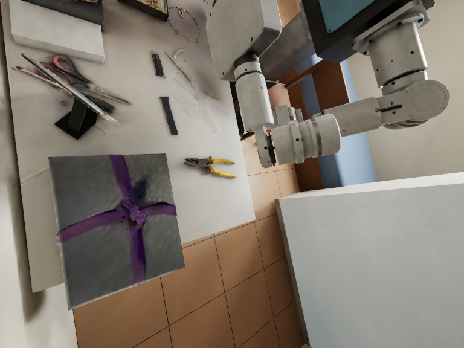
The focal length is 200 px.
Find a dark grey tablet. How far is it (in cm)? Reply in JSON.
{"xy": [85, 102], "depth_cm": 33.5}
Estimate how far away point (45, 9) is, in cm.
47.7
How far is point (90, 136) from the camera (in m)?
0.51
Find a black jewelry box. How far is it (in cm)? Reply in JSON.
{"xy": [159, 14], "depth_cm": 67.1}
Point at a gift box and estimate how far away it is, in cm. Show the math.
Location: (103, 201)
Edges: (105, 155), (126, 288)
Apparent size = sqrt((126 - 105)^2 + (288 - 155)^2) = 135 px
Physical size: about 30.0 cm
Distance from the camera = focal length * physical size / apparent size = 200 * 30.0 / 135 = 44.4 cm
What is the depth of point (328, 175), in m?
1.97
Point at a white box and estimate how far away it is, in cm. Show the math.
Location: (49, 32)
Edges: (51, 51), (60, 12)
Apparent size = sqrt((60 - 51)^2 + (51 - 12)^2) = 40 px
Physical size: about 10.2 cm
Distance from the camera = focal length * physical size / apparent size = 200 * 10.2 / 40 = 51.0 cm
